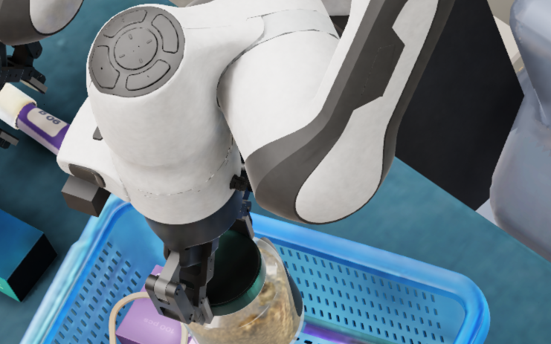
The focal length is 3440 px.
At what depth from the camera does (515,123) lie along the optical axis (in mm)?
3013

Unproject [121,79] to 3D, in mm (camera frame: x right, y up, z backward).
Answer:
(-104, 63, -2332)

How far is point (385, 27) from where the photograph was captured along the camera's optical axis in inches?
88.54

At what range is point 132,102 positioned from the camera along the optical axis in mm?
2330

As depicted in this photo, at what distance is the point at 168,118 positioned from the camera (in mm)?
2347

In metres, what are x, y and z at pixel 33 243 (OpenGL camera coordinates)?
(-0.201, -0.059, -2.845)

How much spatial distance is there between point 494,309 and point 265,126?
46.0 centimetres

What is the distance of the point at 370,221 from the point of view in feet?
9.224

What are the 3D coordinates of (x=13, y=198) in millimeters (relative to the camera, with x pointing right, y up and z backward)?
(-223, -22, -2923)

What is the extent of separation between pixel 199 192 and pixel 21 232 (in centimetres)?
44.7

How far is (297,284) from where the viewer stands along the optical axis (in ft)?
8.987

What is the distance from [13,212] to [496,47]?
0.466m

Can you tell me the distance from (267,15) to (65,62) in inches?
25.16

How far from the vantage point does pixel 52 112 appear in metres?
2.959

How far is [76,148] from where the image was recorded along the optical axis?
97.74 inches

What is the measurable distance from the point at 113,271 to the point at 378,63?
563 millimetres

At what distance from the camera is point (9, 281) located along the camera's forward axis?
2.835 m
